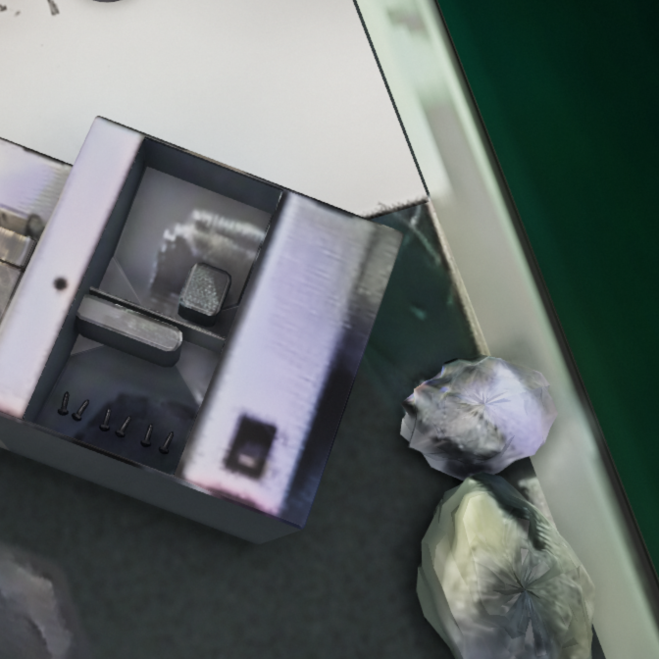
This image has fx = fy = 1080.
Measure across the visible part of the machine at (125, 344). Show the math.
Physical span: about 15.3 cm
Edges: (76, 476), (198, 154)
Span in the image = sqrt((198 - 76)^2 + (476 - 154)^2) = 344 px
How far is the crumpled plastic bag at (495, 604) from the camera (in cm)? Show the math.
Physical span: about 7.6 cm
Edges: (443, 640), (573, 551)
Span in the image = sqrt((573 - 443)^2 + (640 - 551)^2) = 158 px
Distance = focal length * physical span / span in the image = 1080 * 7.6 / 158 = 51.9 cm
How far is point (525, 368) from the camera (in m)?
0.570
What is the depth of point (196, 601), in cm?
52.9
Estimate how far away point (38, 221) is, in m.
0.490
